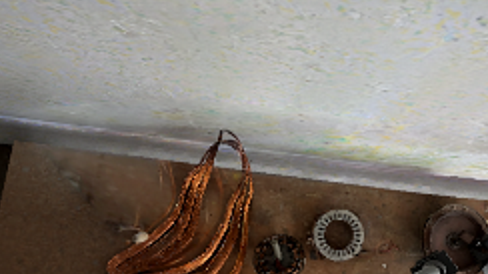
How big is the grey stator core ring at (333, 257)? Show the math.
True size ≈ 14.5 cm
Opposite edges: (335, 208), (335, 262)
Size in pixels = 262 − 208 = 54 px
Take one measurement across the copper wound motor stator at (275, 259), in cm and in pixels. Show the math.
True size ≈ 14.2 cm
Opposite edges: (252, 259), (306, 259)
Size in pixels = 306 − 252 = 54 px
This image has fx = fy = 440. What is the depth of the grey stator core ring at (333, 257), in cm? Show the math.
Distance from the camera = focal length × true size / size in pixels = 440 × 14.5 / 54 = 118.1 cm
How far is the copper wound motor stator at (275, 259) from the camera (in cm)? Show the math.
Distance from the camera = focal length × true size / size in pixels = 440 × 14.2 / 54 = 115.7 cm
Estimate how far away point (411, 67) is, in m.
0.653
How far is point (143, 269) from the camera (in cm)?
115.1
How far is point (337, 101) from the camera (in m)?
0.825
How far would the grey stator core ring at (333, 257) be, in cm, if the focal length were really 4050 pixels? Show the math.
Distance from the camera = focal length × true size / size in pixels = 4050 × 14.5 / 54 = 1087.5 cm
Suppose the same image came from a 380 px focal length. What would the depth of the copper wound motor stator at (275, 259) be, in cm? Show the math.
Distance from the camera = focal length × true size / size in pixels = 380 × 14.2 / 54 = 99.9 cm
